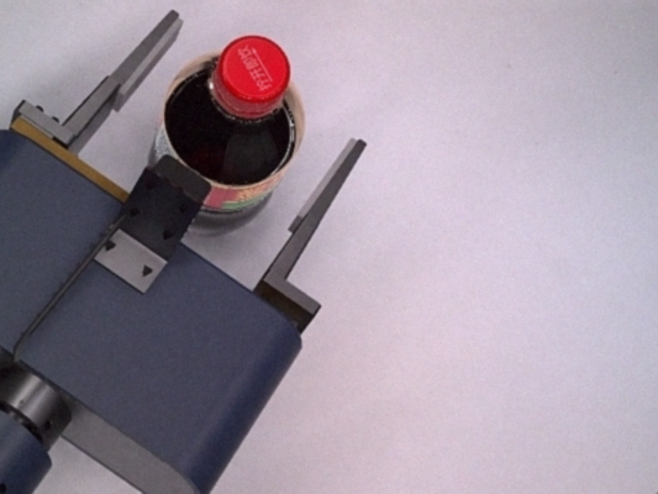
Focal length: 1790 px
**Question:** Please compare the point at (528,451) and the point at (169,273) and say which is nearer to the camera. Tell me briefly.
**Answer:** The point at (169,273) sits closer.

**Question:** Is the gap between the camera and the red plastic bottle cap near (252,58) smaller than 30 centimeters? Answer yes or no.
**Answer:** No.

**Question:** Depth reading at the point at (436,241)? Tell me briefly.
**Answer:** Somewhere near 88.9 centimeters.

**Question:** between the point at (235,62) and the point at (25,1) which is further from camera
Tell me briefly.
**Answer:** The point at (25,1), it's more distant.

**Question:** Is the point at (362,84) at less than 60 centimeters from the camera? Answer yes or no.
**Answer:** No.

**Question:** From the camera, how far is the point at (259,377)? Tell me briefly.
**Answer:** 72.3 centimeters.

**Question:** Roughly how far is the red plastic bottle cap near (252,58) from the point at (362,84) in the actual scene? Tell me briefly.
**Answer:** About 18.8 centimeters, straight-line.

